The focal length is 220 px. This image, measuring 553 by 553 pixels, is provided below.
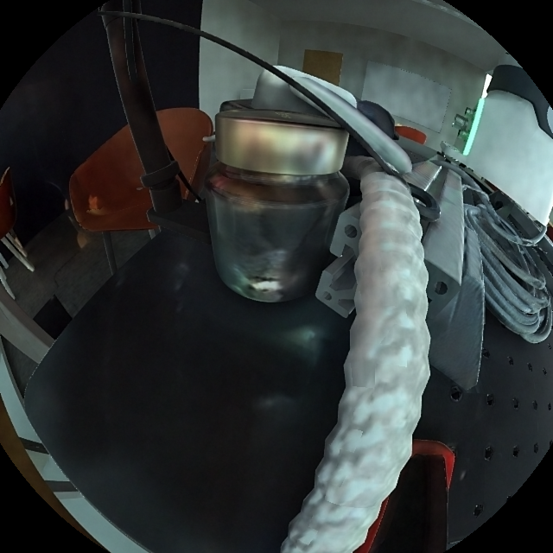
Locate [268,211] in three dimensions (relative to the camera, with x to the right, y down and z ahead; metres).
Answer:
(-0.002, -0.020, 0.065)

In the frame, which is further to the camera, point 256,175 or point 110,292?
point 110,292

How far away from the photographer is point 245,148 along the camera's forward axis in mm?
57

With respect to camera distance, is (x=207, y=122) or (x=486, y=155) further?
(x=207, y=122)

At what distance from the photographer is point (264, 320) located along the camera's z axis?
0.312ft

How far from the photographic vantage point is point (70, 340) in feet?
0.241

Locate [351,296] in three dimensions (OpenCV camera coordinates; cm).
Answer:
(2.6, 0.7, 7.5)

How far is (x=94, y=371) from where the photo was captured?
67 millimetres

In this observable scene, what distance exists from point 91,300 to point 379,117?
20.9 cm

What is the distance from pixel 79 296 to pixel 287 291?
1390 millimetres

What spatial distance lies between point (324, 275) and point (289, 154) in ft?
0.141

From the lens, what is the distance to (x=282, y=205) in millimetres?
64

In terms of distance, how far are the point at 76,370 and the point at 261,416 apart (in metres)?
0.085

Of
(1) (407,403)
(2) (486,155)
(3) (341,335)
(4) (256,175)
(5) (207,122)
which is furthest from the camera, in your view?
(5) (207,122)

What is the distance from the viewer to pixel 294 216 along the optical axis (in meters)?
0.067

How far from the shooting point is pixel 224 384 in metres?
0.074

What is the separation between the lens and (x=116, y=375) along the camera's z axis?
69 mm
